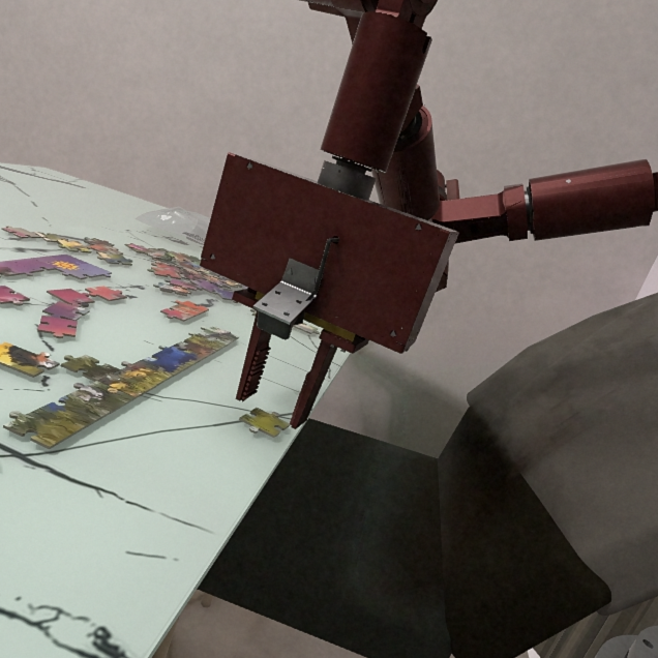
How much distance separates the camera from the clear plastic bag seen at (176,223)?
A: 89.9cm
B: 61.9cm
Answer:
A
How far back from the lens is the olive puzzle strip seen at (51,420)?
A: 22.7cm
B: 32.2cm
Answer:
B
Please report the distance between the lens and the point at (45,435).
A: 65.7cm
B: 30.7cm
C: 14.3cm
D: 140.6cm
Answer:
B
Which object, the point at (41,266) or the point at (319,603), has more distance to the camera?
A: the point at (319,603)
B: the point at (41,266)
Answer:
A
How far back from the lens is the point at (397,120)?
A: 10.6cm
B: 18.7cm
C: 33.3cm
D: 59.1cm
Answer:
C
How much more distant than the point at (370,558) is the point at (465,457)?
A: 23.6cm
B: 14.1cm
Answer:
B
